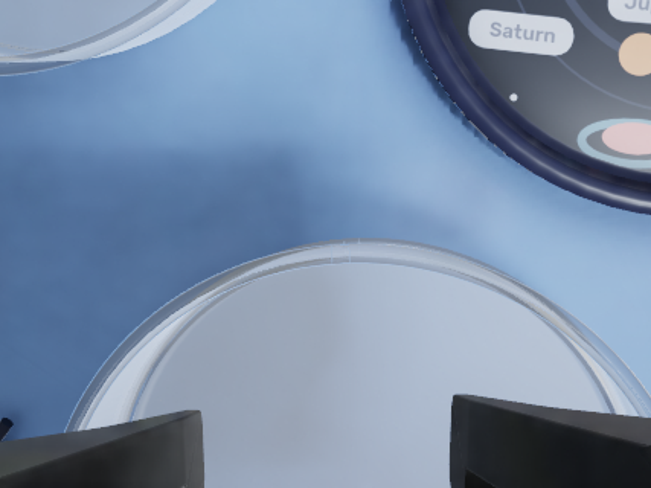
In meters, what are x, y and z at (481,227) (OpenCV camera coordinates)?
(0.034, -0.003, 0.183)

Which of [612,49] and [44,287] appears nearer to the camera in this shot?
[612,49]

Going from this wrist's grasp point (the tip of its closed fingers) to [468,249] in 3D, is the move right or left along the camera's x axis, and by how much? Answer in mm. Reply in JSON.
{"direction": "right", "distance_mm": 31}

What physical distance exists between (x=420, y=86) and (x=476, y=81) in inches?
0.47

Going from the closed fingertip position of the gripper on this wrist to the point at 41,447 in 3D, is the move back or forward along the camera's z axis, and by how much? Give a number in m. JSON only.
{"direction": "back", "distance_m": 0.054}

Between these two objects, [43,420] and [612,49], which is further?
[43,420]

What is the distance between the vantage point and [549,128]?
0.576ft

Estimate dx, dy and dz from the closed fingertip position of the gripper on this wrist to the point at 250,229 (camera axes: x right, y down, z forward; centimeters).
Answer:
(-1.7, -3.5, 5.3)

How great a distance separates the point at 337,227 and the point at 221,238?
26 millimetres

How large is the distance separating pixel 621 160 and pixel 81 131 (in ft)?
0.381

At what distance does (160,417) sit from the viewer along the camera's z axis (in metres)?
0.118

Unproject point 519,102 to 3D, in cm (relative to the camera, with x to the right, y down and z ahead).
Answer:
(4.0, -2.9, 17.5)

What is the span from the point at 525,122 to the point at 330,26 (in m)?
0.046

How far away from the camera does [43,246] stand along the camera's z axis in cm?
19.3

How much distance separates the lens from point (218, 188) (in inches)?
7.37

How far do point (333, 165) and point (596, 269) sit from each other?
0.061 metres

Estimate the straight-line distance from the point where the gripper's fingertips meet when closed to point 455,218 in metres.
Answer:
0.066

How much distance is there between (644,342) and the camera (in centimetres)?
18.3

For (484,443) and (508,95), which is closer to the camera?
(484,443)

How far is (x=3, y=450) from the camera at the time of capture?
7.9 centimetres

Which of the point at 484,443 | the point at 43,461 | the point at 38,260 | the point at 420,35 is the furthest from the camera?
the point at 38,260

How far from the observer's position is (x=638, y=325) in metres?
0.182

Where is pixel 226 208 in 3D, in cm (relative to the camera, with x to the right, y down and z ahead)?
(-2.2, -0.8, 18.8)

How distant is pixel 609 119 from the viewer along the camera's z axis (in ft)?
0.571

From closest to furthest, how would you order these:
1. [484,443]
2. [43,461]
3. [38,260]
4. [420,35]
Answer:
1. [43,461]
2. [484,443]
3. [420,35]
4. [38,260]

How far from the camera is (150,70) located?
0.185 metres

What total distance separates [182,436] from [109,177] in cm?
8.8
